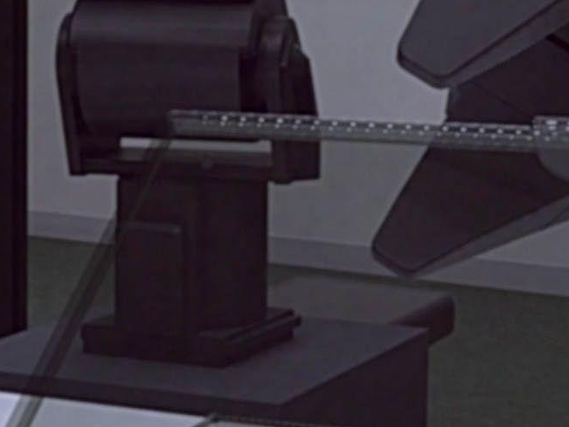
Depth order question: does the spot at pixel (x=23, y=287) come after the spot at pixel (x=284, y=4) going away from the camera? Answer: Yes.
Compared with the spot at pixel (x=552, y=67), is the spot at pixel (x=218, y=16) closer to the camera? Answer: No.
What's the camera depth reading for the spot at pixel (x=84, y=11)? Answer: Maybe 711 mm.
